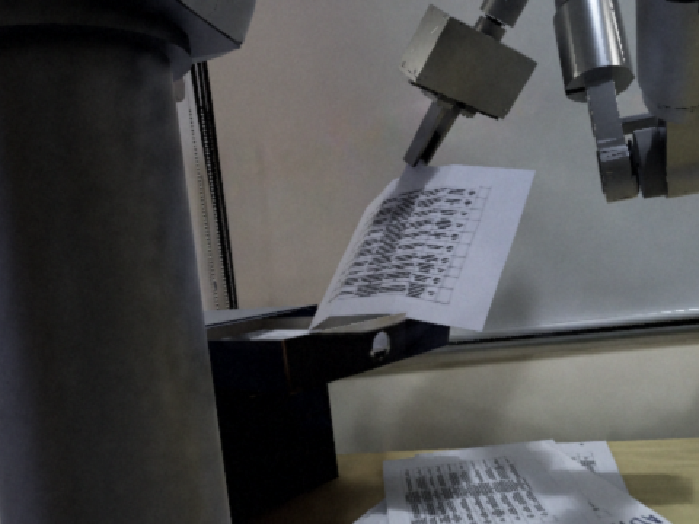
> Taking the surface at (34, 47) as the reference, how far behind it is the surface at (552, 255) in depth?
69.6 cm
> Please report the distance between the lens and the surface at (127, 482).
38.6 cm
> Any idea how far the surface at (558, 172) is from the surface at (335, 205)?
37.6 cm
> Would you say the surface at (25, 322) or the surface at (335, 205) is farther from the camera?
The surface at (335, 205)
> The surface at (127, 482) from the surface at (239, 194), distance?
86.5 cm
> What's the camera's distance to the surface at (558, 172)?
106.3 cm
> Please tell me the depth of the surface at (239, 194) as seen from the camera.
121.1 cm
